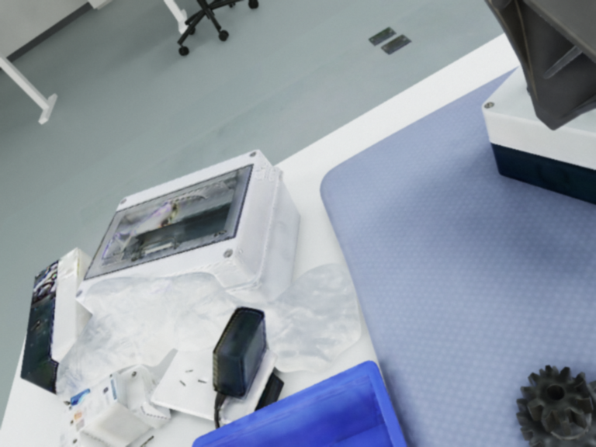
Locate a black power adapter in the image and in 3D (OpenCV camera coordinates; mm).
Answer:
[233,347], at (-50, 96, 383)

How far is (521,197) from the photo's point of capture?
377 millimetres

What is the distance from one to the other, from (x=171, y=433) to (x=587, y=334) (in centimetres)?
34.4

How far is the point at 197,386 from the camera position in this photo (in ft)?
1.38

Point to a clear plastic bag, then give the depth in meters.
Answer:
(313, 329), 0.414 meters

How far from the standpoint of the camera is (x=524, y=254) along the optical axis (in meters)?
0.34

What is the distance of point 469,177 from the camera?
0.42 m

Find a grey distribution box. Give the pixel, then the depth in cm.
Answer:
(236, 228), 42.5 cm

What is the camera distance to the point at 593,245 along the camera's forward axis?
0.33 metres

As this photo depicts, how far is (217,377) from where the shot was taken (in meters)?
0.39

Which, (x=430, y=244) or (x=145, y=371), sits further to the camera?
(x=145, y=371)

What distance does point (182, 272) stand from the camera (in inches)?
16.66

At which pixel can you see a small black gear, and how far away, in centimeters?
(570, 411), 24.4 centimeters

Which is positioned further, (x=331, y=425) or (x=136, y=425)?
(x=136, y=425)

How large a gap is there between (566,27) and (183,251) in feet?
1.13

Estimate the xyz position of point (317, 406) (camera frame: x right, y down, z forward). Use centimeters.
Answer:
(1.3, 12.7, 34.3)

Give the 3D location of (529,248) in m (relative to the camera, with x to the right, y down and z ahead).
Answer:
(0.162, 0.018, 0.345)

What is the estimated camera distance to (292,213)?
0.53m

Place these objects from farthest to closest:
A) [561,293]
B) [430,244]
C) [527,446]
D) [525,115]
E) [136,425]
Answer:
1. [136,425]
2. [430,244]
3. [525,115]
4. [561,293]
5. [527,446]

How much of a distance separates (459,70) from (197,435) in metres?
0.49

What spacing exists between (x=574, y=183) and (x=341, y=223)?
191 millimetres
